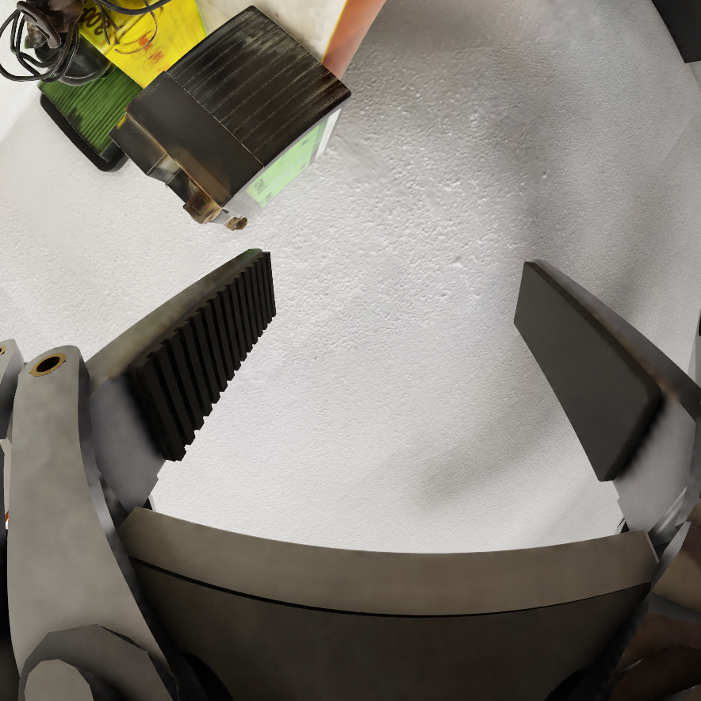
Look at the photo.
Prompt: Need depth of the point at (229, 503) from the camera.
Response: 39.8 centimetres

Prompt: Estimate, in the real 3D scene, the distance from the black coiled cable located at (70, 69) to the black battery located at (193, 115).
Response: 14.2 centimetres

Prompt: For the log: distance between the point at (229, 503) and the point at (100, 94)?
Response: 46.1 centimetres

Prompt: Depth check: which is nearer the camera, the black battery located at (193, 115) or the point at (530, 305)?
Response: the point at (530, 305)

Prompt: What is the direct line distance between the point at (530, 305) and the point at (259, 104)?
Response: 13.1 centimetres

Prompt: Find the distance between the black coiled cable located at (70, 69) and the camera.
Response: 12.4 centimetres

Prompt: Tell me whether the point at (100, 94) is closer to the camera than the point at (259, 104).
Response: no

